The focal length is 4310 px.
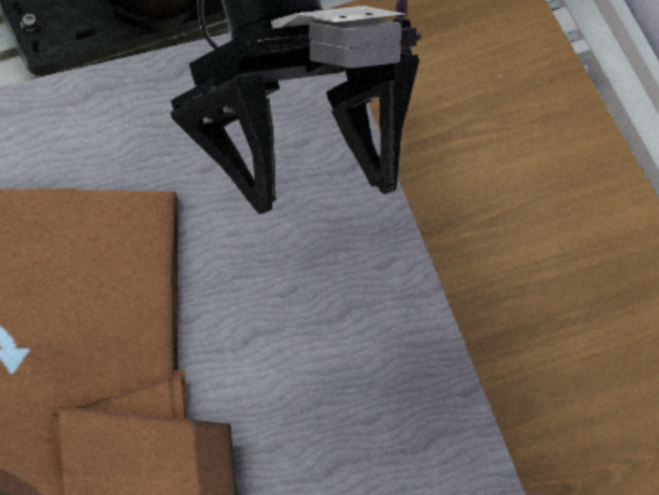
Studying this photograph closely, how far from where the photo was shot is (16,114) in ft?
9.089

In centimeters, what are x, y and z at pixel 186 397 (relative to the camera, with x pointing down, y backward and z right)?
(9.2, -264.6, -8.8)

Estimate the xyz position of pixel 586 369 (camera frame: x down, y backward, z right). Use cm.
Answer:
(7.8, -276.4, 16.5)

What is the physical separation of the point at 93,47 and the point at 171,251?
23.8cm

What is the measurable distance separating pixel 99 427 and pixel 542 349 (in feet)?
1.052

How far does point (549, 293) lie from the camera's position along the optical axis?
2.797 meters

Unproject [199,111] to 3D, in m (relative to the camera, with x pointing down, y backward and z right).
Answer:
(-0.080, -2.540, -0.077)

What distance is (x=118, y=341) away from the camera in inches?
104.68

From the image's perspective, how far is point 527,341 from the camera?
109.27 inches

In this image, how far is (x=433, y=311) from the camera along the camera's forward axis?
268.7 cm

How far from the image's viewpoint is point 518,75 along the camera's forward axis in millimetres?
2901

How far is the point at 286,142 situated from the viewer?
276.2 cm

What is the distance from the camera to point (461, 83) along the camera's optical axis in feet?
9.503

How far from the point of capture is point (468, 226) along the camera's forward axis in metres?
2.828

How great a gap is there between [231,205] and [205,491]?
223mm
